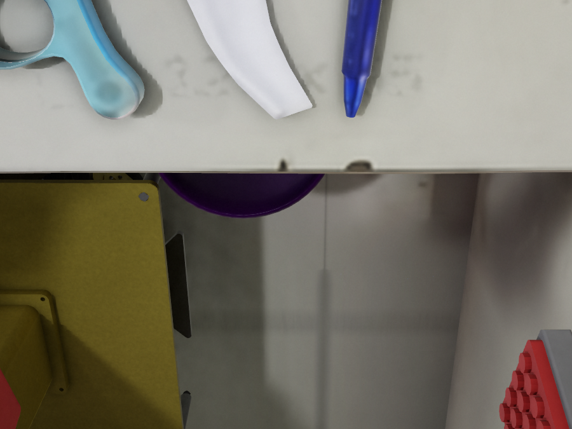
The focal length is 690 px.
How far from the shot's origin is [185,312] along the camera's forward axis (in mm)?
1139

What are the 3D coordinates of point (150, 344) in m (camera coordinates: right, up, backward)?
(-0.195, -0.187, -1.001)

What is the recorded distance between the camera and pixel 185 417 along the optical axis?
1175 millimetres

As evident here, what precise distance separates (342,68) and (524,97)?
0.251ft

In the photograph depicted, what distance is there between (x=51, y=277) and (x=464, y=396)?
0.764 meters

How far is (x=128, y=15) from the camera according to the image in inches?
10.61

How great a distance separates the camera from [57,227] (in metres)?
0.913

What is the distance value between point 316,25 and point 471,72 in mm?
65

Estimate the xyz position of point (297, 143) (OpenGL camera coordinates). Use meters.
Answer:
(0.005, 0.030, -0.293)

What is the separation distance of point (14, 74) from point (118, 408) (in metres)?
0.865

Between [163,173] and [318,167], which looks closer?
[318,167]

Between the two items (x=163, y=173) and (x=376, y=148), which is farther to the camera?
(x=163, y=173)

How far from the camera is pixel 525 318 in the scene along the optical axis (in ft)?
3.044

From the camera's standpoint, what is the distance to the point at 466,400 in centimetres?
126.0

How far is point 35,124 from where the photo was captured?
0.291m

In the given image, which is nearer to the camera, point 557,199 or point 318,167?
point 318,167

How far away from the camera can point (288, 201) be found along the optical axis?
0.899 m
